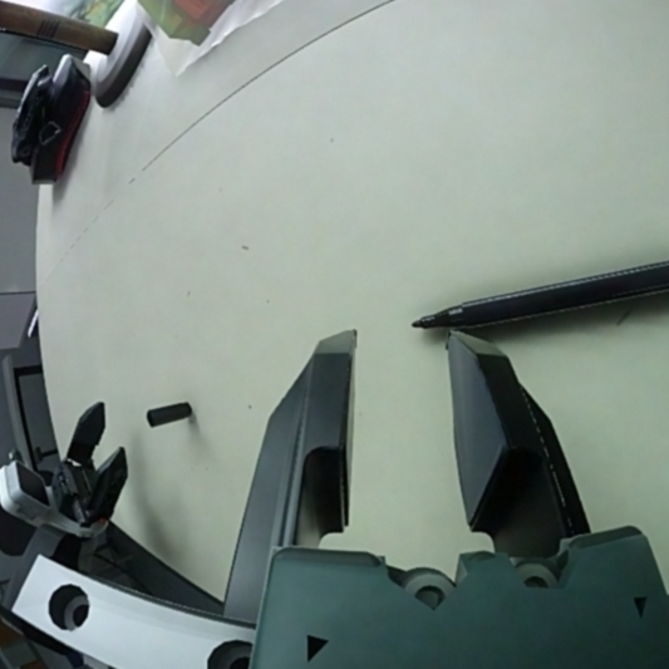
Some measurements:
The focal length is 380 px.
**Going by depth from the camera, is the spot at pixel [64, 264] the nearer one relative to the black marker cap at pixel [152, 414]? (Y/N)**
N.

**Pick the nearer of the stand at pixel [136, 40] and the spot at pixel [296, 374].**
spot at pixel [296, 374]

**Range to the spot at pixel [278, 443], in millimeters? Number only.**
65

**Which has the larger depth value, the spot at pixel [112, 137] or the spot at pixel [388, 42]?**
spot at pixel [112, 137]

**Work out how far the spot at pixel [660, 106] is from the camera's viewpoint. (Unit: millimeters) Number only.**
82

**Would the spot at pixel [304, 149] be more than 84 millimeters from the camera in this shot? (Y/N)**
Y.

